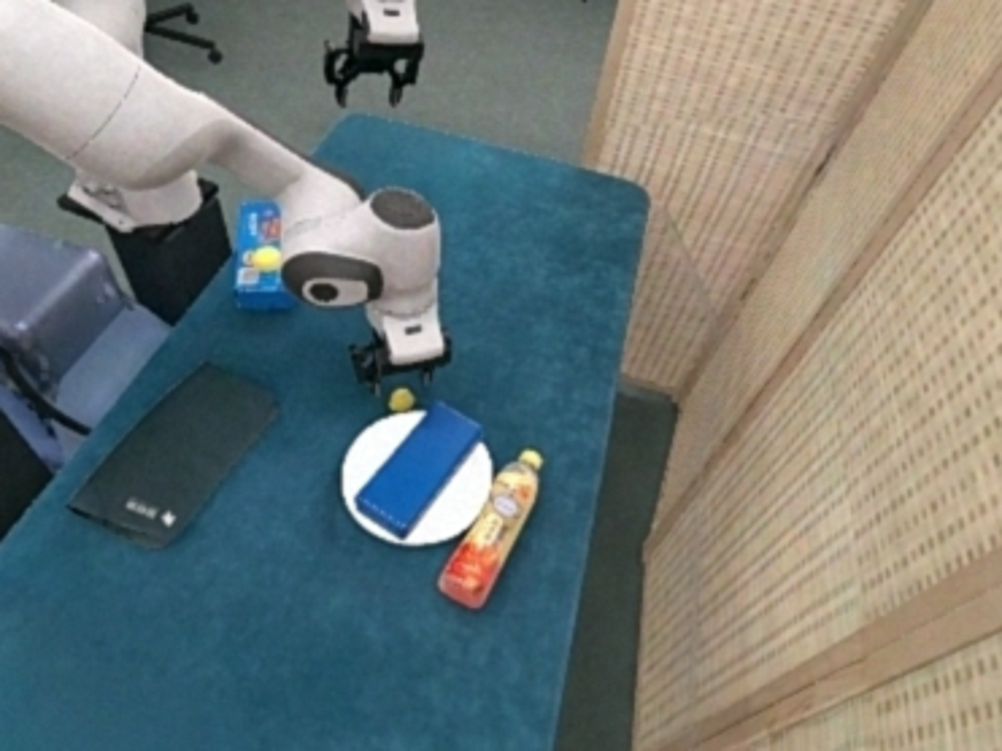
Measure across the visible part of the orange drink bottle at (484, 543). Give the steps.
Real size ~ 19.7 cm
Endpoints: (457, 599), (526, 461)
Size in pixels = sqrt((526 - 457)**2 + (599 - 461)**2) = 154 px
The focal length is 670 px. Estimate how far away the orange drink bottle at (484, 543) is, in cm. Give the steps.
Distance from the camera = focal length * real size / size in pixels = 670 * 19.7 / 154 = 85.7 cm
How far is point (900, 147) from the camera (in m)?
0.962
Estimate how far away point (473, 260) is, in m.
1.256
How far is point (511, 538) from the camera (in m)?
0.875
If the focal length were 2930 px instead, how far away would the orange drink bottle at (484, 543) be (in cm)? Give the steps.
Distance from the camera = focal length * real size / size in pixels = 2930 * 19.7 / 154 = 374.8 cm
